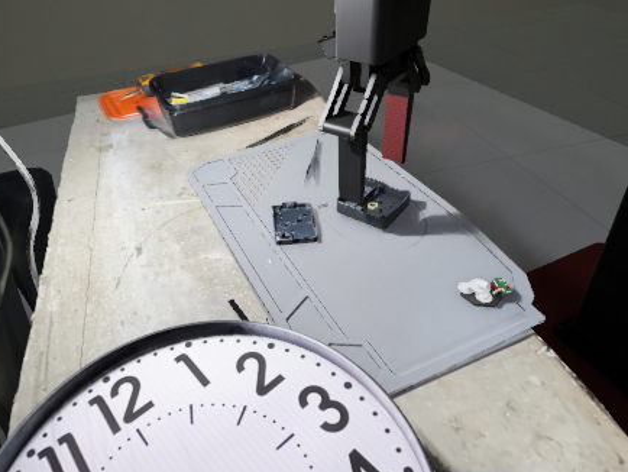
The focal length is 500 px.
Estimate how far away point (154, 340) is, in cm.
35.6
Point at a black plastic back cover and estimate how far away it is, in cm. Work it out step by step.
Location: (291, 229)
Edge pixels: (273, 225), (315, 220)
Size in the image = √((315 − 273)² + (225 − 220)²) = 42 px
Physical size ≈ 4.2 cm
Distance from the camera = focal length × physical size ÷ size in the image = 500 × 4.2 ÷ 42 = 50.0 cm
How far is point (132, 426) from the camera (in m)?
0.308
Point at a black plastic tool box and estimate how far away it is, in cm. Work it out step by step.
Location: (197, 78)
Edge pixels: (160, 109), (298, 74)
Size in the image = √((298 − 160)² + (109 − 74)²) = 142 px
Physical size ≈ 19.6 cm
Distance from the camera = focal length × physical size ÷ size in the image = 500 × 19.6 ÷ 142 = 69.0 cm
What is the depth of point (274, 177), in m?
0.575
